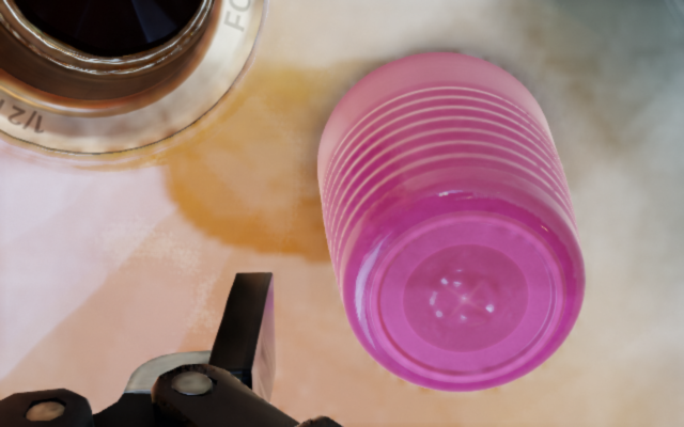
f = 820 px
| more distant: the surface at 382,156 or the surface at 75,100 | surface at 75,100 |
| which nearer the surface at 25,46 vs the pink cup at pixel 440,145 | pink cup at pixel 440,145 |
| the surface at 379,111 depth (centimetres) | 22.5 |
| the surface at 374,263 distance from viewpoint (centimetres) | 18.6 |
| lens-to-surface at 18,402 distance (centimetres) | 10.8 |
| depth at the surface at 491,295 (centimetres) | 19.0 |
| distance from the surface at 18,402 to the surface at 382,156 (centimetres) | 11.6 |
